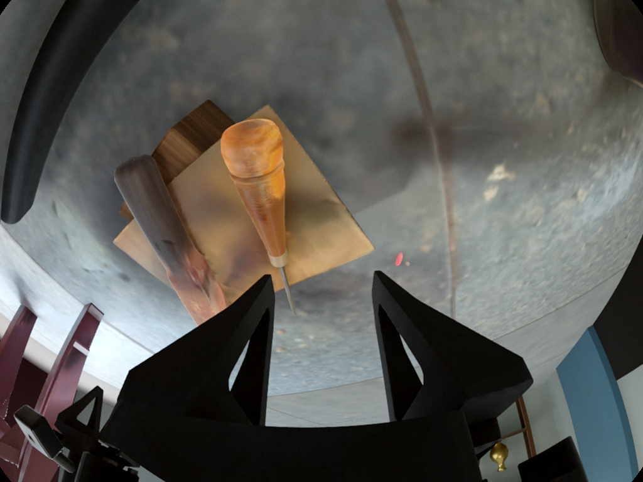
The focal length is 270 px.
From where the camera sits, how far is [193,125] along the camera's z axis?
0.184 meters

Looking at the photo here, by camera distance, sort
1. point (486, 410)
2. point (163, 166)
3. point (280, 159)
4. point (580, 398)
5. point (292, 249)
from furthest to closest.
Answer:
point (580, 398) > point (292, 249) > point (163, 166) > point (280, 159) > point (486, 410)

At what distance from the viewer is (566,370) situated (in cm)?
102.4

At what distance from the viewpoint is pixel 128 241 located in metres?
0.232

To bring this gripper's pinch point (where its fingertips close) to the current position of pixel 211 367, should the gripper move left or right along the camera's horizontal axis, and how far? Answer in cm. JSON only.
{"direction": "left", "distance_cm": 2.4}

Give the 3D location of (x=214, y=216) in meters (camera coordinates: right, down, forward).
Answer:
(-0.090, -0.021, 0.214)

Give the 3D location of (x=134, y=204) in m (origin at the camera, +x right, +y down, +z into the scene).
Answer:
(-0.135, -0.027, 0.162)

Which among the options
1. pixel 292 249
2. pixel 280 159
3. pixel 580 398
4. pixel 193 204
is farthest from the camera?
pixel 580 398

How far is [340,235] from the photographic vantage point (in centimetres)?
23.1

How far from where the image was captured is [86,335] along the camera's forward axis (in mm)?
491

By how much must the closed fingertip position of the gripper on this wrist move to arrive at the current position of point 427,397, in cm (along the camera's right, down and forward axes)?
(2.6, 2.0, -6.3)

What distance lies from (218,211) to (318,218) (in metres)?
0.083

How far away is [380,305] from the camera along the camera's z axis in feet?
0.347

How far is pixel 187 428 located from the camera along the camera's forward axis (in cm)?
3.6

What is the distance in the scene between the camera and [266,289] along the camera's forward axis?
0.337ft

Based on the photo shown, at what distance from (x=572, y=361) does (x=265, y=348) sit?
5.793 feet

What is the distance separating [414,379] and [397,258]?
0.298 metres

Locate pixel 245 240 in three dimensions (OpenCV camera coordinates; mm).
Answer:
(-68, 0, 234)

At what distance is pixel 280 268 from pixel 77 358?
66.2cm

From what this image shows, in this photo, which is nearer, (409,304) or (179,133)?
(409,304)

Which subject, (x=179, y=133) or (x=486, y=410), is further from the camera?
(x=179, y=133)

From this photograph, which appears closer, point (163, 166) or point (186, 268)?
point (163, 166)

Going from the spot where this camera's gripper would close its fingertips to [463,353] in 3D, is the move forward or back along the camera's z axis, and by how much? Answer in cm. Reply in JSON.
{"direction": "back", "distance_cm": 6.8}

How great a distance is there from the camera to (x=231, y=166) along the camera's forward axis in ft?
0.481

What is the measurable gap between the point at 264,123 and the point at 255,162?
2.6cm

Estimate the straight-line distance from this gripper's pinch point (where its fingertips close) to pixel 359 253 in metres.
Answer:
0.134

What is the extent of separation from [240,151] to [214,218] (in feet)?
0.314
